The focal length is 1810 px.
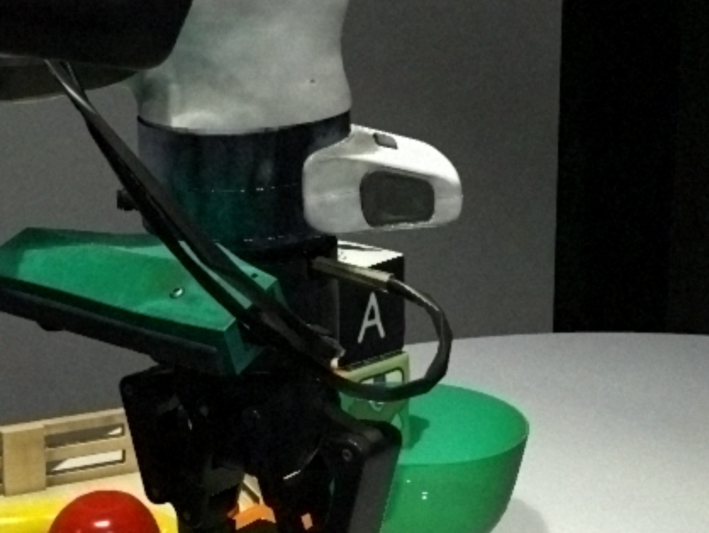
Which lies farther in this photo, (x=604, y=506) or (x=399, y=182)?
(x=604, y=506)

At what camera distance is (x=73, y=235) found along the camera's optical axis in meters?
0.725

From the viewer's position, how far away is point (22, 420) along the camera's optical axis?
6.805ft

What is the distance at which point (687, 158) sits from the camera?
7.650 ft

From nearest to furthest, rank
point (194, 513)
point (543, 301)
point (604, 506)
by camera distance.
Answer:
point (194, 513) < point (604, 506) < point (543, 301)

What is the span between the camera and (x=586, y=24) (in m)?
2.266

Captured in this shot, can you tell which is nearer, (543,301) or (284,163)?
(284,163)

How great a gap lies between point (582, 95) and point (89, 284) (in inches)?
65.73

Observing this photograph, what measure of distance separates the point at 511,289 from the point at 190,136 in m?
1.638

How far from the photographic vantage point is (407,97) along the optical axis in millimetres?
2180

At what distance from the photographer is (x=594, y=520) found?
1285 millimetres

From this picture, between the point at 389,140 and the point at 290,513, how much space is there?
0.161 meters

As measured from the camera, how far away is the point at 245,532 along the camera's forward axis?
825mm

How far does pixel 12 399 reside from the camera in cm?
206.2

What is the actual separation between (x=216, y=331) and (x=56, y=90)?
0.453 ft

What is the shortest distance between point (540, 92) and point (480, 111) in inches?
3.35

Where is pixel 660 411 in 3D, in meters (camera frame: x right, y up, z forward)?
(0.247, -0.117, 1.489)

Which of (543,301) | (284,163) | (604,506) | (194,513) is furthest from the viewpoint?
(543,301)

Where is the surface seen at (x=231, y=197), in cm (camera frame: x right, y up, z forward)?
(-4.8, 2.7, 70.6)

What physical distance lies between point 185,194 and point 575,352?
37.69 inches

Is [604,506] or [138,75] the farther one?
[604,506]

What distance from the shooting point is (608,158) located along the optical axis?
7.656 feet

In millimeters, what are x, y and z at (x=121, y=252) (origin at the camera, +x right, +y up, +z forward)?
(-90, 6, 699)
